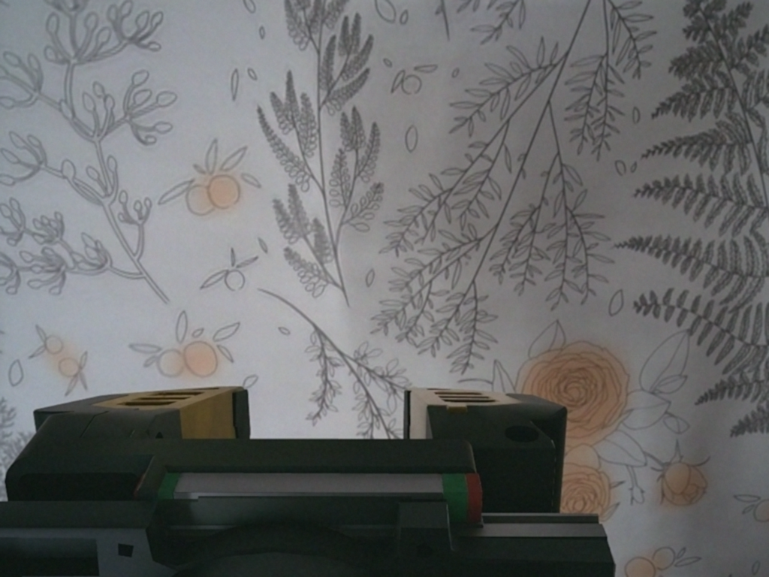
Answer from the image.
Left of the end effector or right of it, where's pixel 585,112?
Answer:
Hmm, right.
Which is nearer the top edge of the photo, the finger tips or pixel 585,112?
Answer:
Pixel 585,112 is nearer the top of the photo than the finger tips.
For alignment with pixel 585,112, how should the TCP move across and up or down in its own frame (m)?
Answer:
You'd move 0.078 metres right and 0.065 metres up.
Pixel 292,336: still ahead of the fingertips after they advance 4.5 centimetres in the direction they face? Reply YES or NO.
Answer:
YES
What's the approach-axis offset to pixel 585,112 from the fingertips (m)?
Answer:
Looks like 0.078 metres.
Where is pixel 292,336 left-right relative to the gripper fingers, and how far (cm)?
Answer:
Estimate: 1.6 centimetres left.
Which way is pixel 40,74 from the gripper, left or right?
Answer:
Going by the photo, left.
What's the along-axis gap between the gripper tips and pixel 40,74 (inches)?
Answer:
Pixel 40,74 is 2.6 inches ahead.
